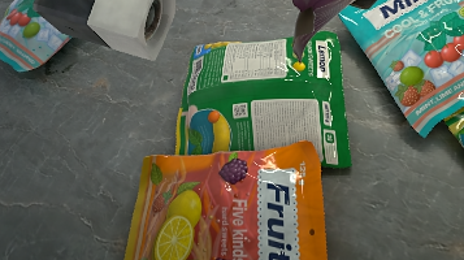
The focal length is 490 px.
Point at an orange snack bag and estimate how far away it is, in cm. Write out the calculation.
Position in the image: (226, 241)
Endpoints: (128, 237), (326, 233)
Size in pixels = √((326 - 128)² + (237 - 233)²) = 198 px
True size ≈ 15.5 cm
Distance = focal length × true size / size in pixels = 490 × 15.5 / 198 = 38.4 cm
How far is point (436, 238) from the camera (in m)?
0.369
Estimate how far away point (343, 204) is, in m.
0.396
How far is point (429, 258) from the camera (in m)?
0.361
